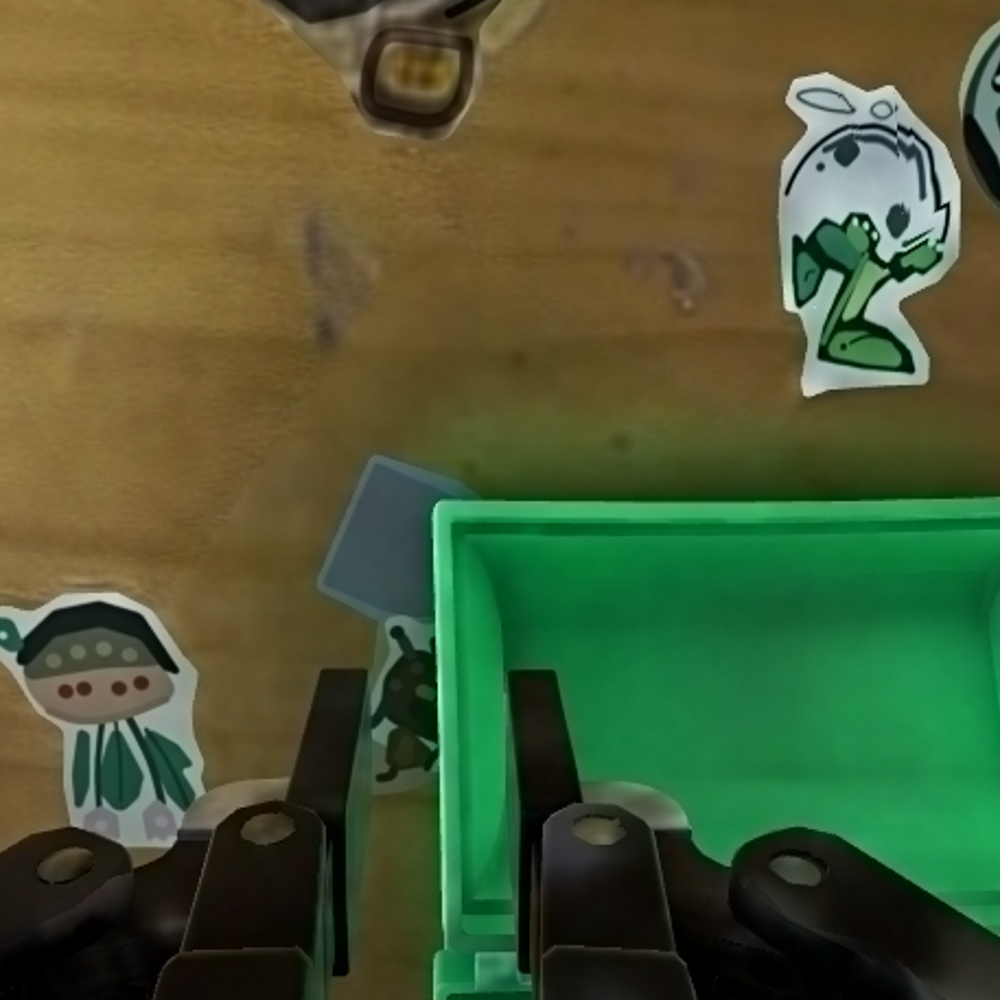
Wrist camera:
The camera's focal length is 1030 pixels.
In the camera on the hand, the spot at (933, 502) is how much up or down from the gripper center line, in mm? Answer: 23 up
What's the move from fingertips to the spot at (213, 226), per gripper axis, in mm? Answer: 46 left, 73 up, 70 forward
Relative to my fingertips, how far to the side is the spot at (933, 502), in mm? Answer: 90 right
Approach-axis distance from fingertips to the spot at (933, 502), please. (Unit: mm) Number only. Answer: 43
